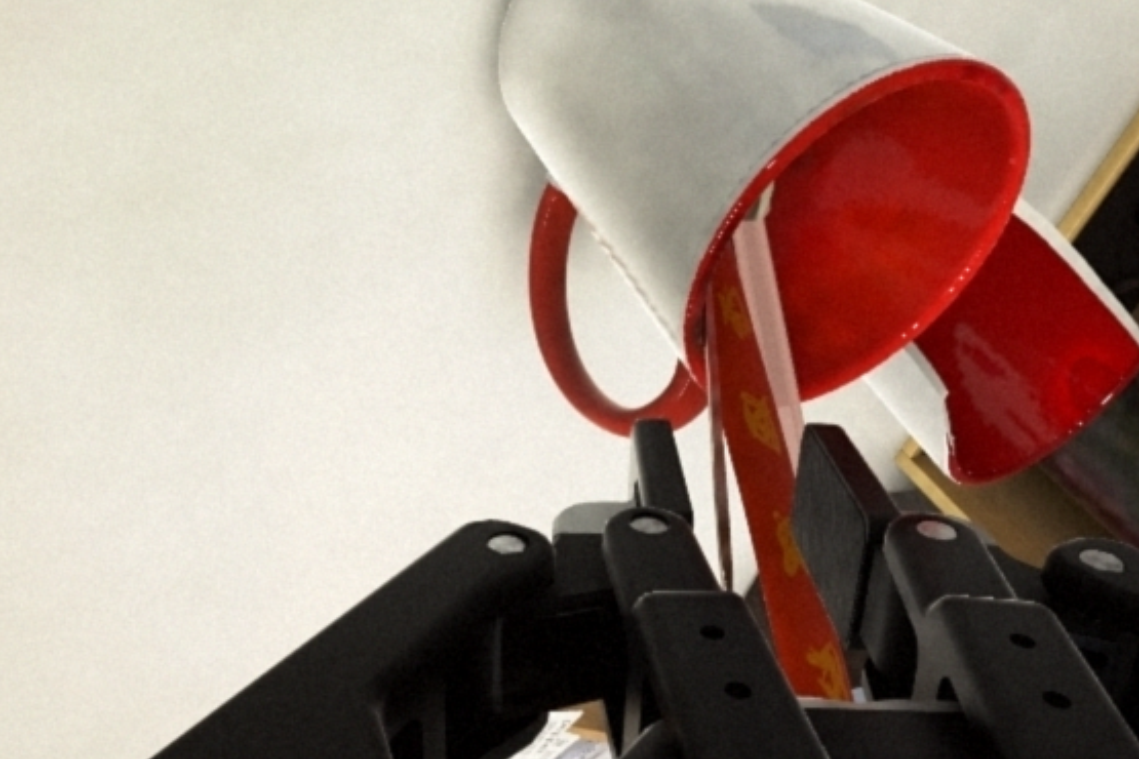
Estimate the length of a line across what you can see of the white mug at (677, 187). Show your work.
Actual size ≈ 12.6 cm
Endpoints: (504, 103), (937, 315)
Apparent size = √((937 - 504)² + (315 - 103)²) = 482 px
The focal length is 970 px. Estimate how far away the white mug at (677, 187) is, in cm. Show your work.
Distance = focal length × actual size / apparent size = 970 × 12.6 / 482 = 25.4 cm
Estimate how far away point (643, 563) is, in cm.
11.6
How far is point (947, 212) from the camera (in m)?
0.236
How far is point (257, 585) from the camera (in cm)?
37.4
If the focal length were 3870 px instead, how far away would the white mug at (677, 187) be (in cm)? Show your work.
Distance = focal length × actual size / apparent size = 3870 × 12.6 / 482 = 101.2 cm
